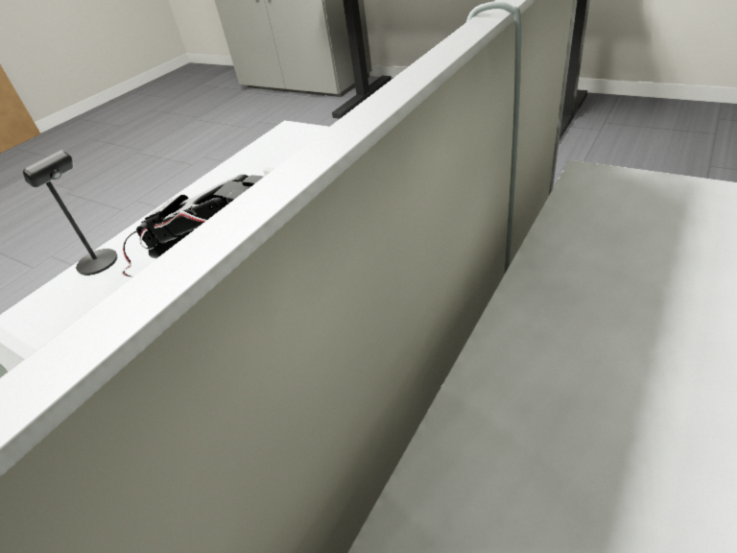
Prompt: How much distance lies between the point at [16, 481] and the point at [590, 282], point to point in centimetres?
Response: approx. 68.6 centimeters

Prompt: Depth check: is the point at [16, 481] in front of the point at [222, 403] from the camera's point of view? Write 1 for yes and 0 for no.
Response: 1

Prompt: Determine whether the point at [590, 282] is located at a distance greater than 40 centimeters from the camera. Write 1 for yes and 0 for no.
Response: 1

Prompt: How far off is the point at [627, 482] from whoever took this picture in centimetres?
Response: approx. 49.2 centimeters

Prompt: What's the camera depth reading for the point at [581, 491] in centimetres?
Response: approx. 49.2 centimeters

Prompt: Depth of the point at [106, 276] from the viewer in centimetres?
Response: approx. 87.4 centimeters

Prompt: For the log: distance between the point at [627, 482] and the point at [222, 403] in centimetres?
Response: approx. 41.0 centimeters

